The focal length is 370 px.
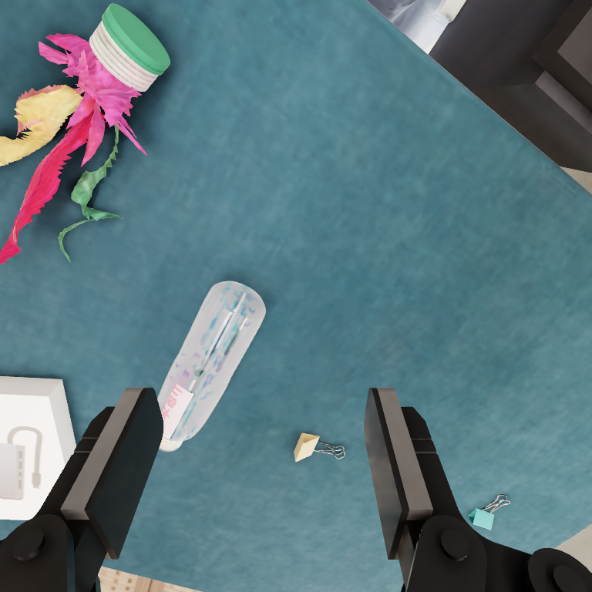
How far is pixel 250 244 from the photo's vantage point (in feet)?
1.043

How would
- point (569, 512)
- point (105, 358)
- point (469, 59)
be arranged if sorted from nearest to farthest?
point (105, 358)
point (469, 59)
point (569, 512)

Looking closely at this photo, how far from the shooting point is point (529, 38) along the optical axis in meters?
0.311

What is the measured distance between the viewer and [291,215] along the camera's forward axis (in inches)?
12.13

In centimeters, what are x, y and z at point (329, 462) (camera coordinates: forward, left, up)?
(44.6, -4.0, -20.0)

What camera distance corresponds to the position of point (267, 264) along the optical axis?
1.072ft

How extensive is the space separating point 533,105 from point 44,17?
1.208ft

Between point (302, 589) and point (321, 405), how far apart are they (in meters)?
0.372

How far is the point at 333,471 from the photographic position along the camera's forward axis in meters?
0.453

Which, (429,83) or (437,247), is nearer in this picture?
(429,83)

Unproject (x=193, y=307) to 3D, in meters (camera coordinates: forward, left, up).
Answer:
(0.343, 0.094, -0.011)

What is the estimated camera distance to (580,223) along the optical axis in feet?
1.057

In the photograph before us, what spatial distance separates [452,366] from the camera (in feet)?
1.271

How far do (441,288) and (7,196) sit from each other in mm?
372

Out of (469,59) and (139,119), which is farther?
(469,59)

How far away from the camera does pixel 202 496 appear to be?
0.463 metres
